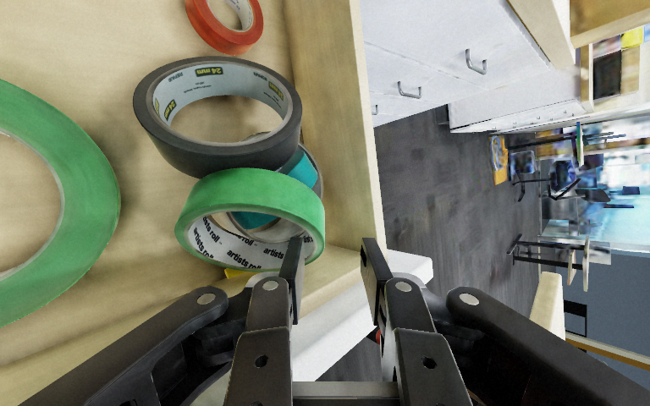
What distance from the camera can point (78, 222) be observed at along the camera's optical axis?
11.6 centimetres

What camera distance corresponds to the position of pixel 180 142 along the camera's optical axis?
0.114 metres

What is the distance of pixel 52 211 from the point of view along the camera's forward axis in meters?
0.127

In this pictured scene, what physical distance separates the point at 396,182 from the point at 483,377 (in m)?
1.627

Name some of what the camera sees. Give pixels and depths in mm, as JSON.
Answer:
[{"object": "small red tape", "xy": [238, 41], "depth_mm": 172}, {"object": "drawer", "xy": [382, 63], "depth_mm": 421}, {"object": "dark grey tape", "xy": [162, 103], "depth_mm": 140}, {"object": "green tape", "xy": [256, 185], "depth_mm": 117}]

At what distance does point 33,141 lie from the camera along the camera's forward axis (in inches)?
4.17

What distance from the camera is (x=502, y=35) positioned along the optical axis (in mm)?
385

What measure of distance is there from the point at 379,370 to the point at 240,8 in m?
1.889

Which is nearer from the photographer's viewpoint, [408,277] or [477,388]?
[477,388]

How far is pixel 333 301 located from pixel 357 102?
0.147 meters

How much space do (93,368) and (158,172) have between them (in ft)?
0.461

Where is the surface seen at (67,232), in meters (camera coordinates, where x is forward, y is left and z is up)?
(0.113, 0.130, -0.015)

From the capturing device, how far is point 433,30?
0.340 metres

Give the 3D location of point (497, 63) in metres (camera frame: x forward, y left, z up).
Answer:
(0.516, -0.396, 0.320)

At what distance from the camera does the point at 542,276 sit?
1.152 ft

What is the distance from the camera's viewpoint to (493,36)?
387mm

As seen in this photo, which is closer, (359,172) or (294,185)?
(294,185)

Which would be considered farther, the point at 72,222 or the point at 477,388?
the point at 72,222
